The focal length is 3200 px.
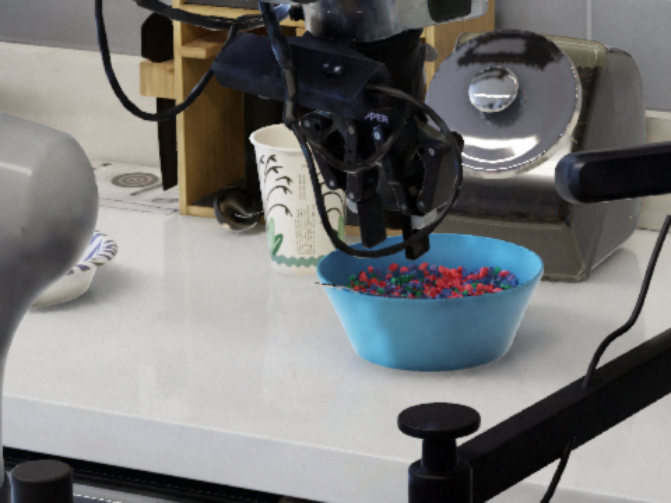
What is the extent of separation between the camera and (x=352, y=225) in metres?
2.752

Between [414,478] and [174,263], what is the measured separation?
40.75 inches

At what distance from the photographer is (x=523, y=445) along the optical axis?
173.5 cm

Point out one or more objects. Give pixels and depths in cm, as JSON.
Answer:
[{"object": "blue bowl", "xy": [376, 317], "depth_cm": 238.6}]

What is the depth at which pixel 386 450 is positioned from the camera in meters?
2.249

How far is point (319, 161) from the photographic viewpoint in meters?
2.337

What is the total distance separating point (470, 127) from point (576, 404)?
818 mm

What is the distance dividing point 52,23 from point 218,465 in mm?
821

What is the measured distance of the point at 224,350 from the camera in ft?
8.106

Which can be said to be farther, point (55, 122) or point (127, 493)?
point (55, 122)

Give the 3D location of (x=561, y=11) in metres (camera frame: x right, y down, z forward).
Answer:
(0.194, -0.207, 2.759)

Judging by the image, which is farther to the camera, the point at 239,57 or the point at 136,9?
the point at 136,9

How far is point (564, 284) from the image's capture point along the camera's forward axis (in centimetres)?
261.1

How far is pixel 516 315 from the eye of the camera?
2412 mm

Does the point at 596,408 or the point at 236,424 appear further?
the point at 236,424

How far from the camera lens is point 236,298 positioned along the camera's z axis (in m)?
2.596

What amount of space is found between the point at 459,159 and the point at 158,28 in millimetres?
724

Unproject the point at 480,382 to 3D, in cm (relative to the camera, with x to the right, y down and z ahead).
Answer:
(10.8, 9.7, 238.4)
